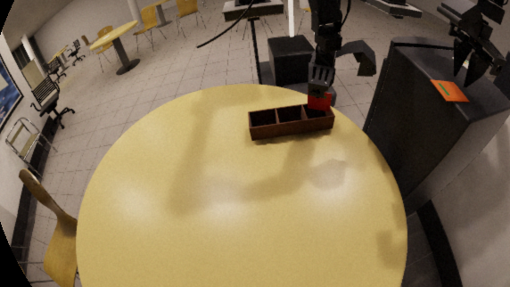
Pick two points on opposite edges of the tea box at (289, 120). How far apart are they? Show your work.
Actual span ≈ 25.4 cm
Edges: (248, 126), (334, 114)
Span in the image = √((334 - 248)² + (126 - 114)²) = 87 px
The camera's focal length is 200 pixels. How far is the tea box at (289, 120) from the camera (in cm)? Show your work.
Depth = focal length · actual span / span in the image = 200 · 25.4 / 87 = 58.4 cm
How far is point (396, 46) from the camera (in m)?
0.41
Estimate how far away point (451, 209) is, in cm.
69.6
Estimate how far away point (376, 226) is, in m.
0.37
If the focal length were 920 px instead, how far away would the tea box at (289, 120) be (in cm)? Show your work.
Depth = focal length · actual span / span in the image = 920 · 25.4 / 87 = 268.6 cm
